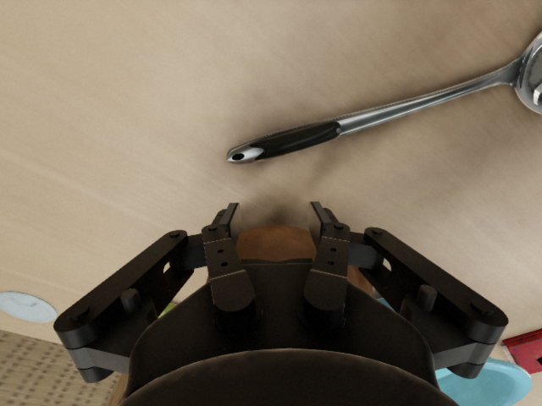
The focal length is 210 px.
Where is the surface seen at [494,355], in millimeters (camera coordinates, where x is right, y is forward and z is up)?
(420, 391, -287)

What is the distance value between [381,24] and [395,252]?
146mm

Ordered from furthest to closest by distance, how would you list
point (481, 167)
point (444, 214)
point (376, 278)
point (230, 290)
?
1. point (444, 214)
2. point (481, 167)
3. point (376, 278)
4. point (230, 290)

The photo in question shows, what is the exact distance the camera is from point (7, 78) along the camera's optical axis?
151 mm

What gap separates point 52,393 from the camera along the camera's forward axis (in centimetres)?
50.8

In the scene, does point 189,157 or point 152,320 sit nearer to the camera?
point 152,320

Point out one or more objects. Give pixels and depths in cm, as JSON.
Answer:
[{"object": "round lid", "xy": [29, 302], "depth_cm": 29.4}, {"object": "metal ladle", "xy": [531, 60], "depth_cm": 14.5}]

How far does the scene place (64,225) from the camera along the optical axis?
0.733 ft

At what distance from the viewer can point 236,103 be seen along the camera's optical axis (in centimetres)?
16.0

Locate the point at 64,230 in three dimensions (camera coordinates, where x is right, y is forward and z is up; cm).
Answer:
(-22.5, 22.7, -3.0)

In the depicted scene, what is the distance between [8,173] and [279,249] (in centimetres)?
25.7

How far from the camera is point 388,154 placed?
182 mm

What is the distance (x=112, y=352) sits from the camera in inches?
2.40

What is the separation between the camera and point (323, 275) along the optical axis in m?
0.068

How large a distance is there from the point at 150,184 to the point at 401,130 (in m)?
0.228

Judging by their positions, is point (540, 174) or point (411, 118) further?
point (540, 174)

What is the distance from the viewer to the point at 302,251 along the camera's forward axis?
0.499 ft

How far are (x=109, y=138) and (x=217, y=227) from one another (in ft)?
0.457
